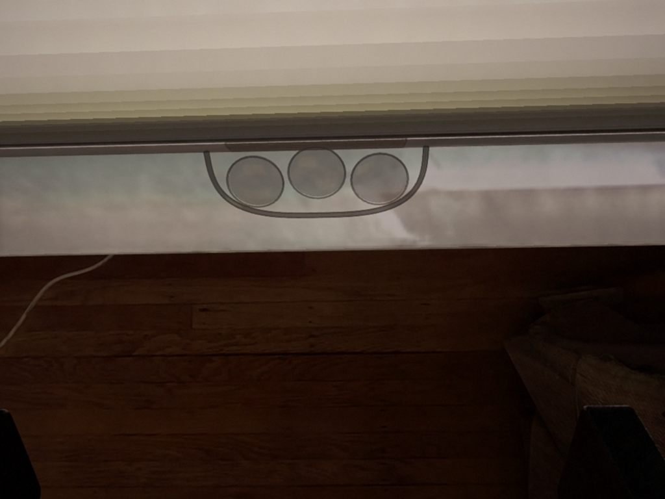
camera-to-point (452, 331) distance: 1139 mm
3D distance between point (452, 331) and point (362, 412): 241 mm
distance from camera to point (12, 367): 1160 mm
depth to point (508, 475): 1135 mm
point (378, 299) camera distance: 1143 mm
